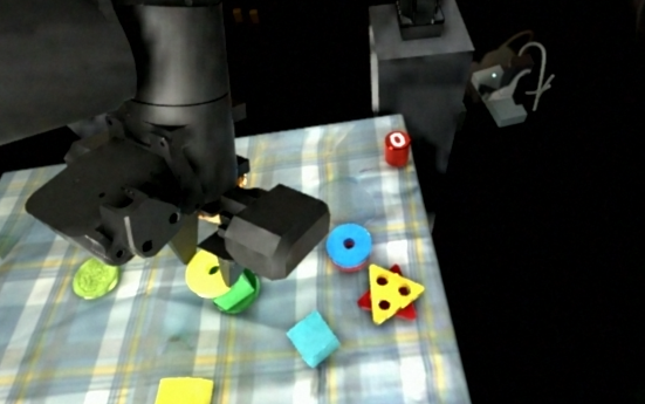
farther from viewpoint the point at (344, 8) vs the red cylinder seen at (400, 146): point at (344, 8)
the yellow cube seen at (187, 394) compared to the blue disc seen at (363, 250), nearer: yellow cube
the light green round cookie seen at (91, 287) range from camera (cm): 37
estimated 3D distance, the light green round cookie seen at (91, 287) to the yellow triangle seen at (383, 292) (cm): 29
the yellow cube seen at (187, 394) to the red cylinder seen at (400, 146) straight line (cm): 29
the turquoise cube seen at (314, 341) range from camera (cm): 29
range the blue disc seen at (363, 250) to the turquoise cube seen at (314, 341) (cm): 10
3D dist the point at (594, 260) to the point at (344, 8) (cm): 169
